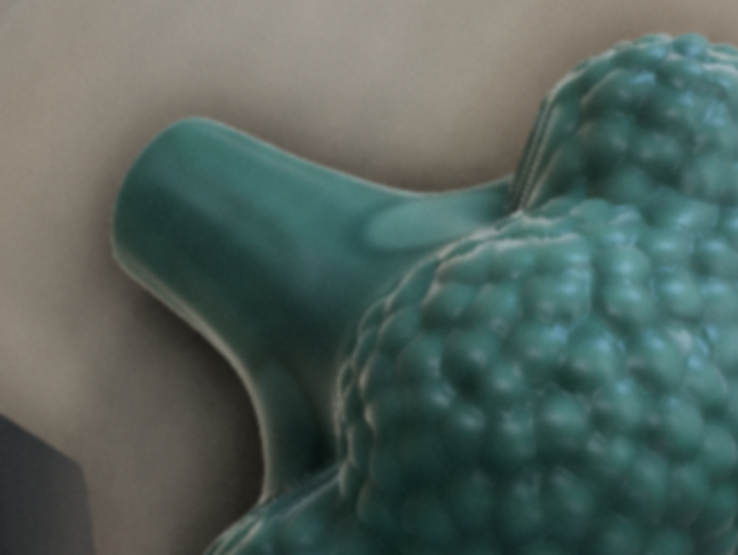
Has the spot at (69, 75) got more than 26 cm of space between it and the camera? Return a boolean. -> false
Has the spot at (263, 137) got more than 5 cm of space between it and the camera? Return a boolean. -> true
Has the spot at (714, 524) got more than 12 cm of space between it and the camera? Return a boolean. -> false
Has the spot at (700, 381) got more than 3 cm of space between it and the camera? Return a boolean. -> true
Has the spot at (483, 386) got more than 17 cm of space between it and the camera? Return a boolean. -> false
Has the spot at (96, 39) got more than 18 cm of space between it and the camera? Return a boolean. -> false
